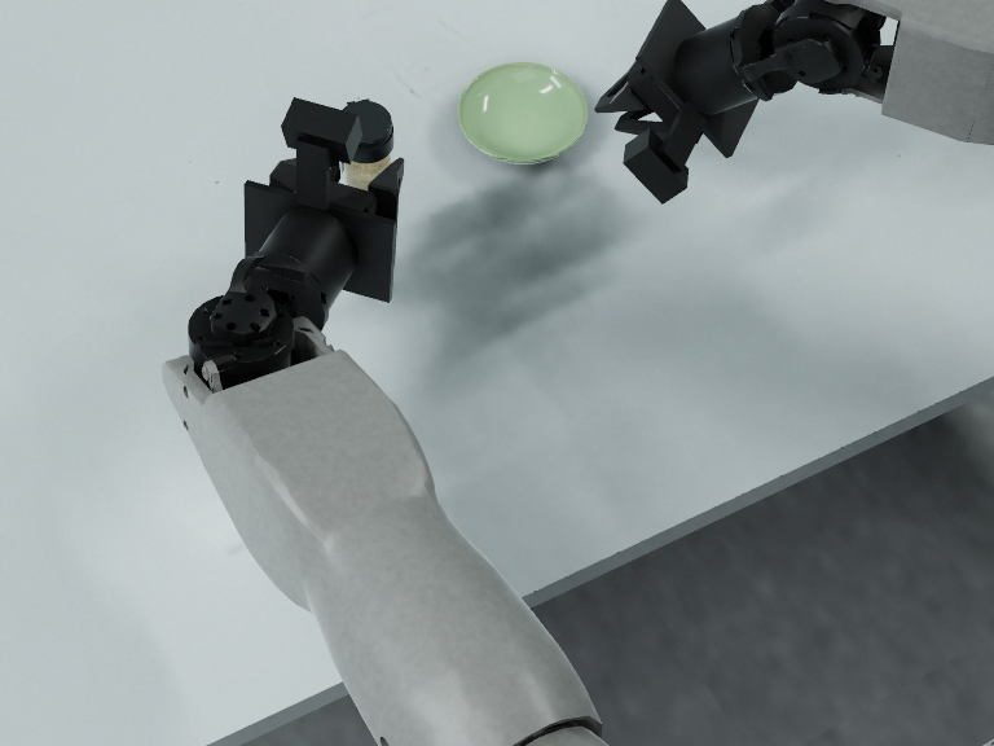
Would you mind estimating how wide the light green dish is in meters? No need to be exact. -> about 0.1 m
